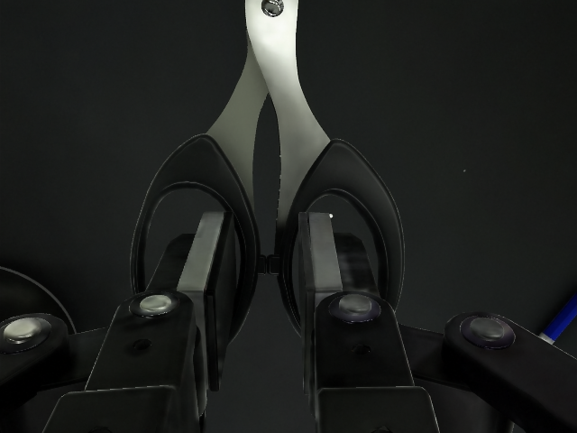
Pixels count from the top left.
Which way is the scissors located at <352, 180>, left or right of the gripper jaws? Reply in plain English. To grasp the scissors located at <352, 180>, the jaws have to slide right.
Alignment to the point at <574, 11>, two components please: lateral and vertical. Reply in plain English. The gripper is lined up with the point at <574, 11> once it moves 135 millimetres to the right and 45 millimetres up.
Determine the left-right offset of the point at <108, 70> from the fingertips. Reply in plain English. The lateral offset of the point at <108, 70> from the gripper fingertips is 72 millimetres to the left.
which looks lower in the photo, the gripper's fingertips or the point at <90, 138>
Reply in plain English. The gripper's fingertips are lower in the photo.
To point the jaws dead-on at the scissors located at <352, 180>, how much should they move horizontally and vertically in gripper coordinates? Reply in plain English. The alignment correction needed for the scissors located at <352, 180> in the tool frame is 20 millimetres to the right and 15 millimetres up.
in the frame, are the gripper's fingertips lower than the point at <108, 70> Yes.
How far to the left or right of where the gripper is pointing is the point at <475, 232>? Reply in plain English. For the fingers to line up with the point at <475, 232>, the hand should shift 98 millimetres to the right.
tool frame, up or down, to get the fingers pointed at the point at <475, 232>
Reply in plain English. In the gripper's own frame, pointing straight at the point at <475, 232> requires the gripper to move down.
